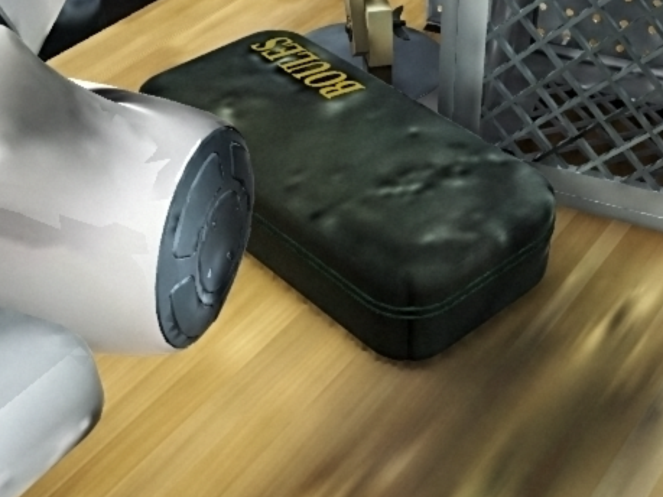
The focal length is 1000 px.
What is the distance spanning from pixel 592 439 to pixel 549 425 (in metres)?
0.03

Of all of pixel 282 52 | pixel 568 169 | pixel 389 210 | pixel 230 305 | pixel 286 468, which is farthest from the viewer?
pixel 282 52

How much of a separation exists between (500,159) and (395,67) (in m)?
0.26

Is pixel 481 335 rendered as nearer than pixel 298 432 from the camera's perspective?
No

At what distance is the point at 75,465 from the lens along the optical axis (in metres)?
0.59

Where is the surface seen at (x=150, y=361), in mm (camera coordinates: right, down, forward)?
(-116, 73, 655)

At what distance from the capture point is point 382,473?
0.58 metres

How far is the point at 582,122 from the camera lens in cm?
81.5

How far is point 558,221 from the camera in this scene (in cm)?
74.5

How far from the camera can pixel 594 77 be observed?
86.6 centimetres

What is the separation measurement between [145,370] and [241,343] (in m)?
0.06

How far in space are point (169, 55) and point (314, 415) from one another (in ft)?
1.50

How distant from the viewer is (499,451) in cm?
58.6

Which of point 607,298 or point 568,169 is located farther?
point 568,169

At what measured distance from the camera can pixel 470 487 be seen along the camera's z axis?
1.863ft

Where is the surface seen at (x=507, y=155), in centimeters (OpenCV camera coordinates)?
(12.0, -6.4, 68.2)

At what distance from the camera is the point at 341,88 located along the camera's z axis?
75.0cm

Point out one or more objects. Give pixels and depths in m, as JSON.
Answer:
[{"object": "dark green case", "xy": [434, 240], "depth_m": 0.616}, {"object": "grey panel", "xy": [494, 9], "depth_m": 0.771}]
